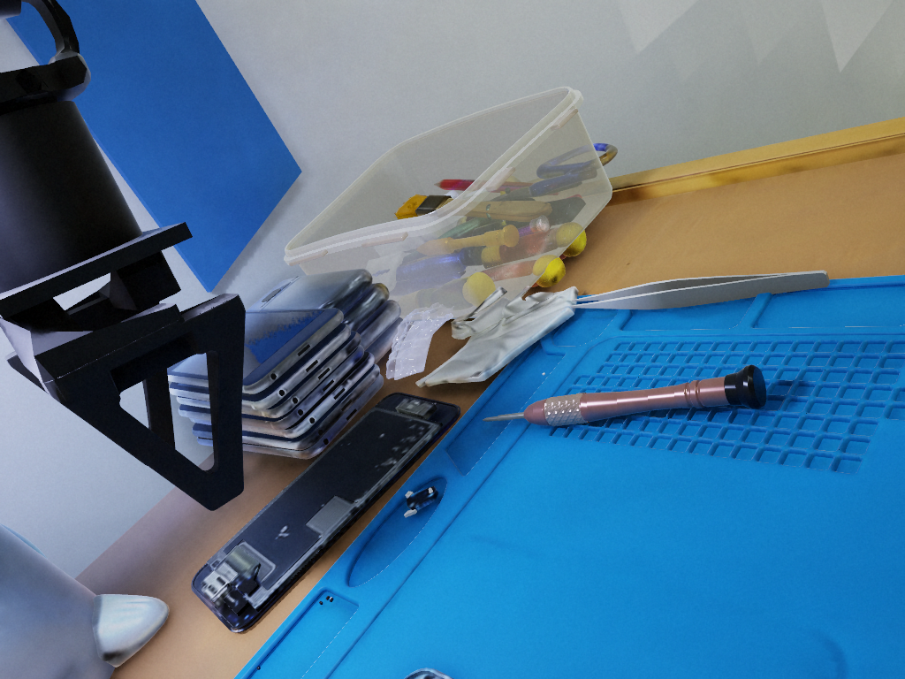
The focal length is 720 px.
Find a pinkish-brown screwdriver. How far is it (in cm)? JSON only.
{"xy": [734, 393], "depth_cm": 23.9}
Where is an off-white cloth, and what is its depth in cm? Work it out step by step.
Position in the image: (528, 322)
Edge pixels: (419, 387), (547, 292)
Span in pixels = √((547 − 419)² + (387 − 292)²) = 159 px
Physical span ≈ 8.4 cm
Distance from the camera = focal length × physical span / span in pixels = 720 × 8.4 / 159 = 38.0 cm
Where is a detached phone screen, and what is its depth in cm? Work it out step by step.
Position in the image: (395, 433)
Edge pixels: (212, 611), (425, 397)
Span in pixels = √((425 − 212)² + (611 − 397)²) = 302 px
Physical span ≈ 13.4 cm
Distance from the camera = focal length × physical span / span in pixels = 720 × 13.4 / 302 = 31.9 cm
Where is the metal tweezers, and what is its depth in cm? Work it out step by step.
Position in the image: (696, 295)
Edge pixels: (571, 306), (828, 274)
Span in pixels = √((828 − 571)² + (306 − 274)²) = 259 px
Physical span ≈ 11.7 cm
Distance from the camera = focal length × physical span / span in pixels = 720 × 11.7 / 259 = 32.5 cm
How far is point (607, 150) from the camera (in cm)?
44.0
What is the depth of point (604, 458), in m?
0.260
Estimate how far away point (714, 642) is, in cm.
18.1
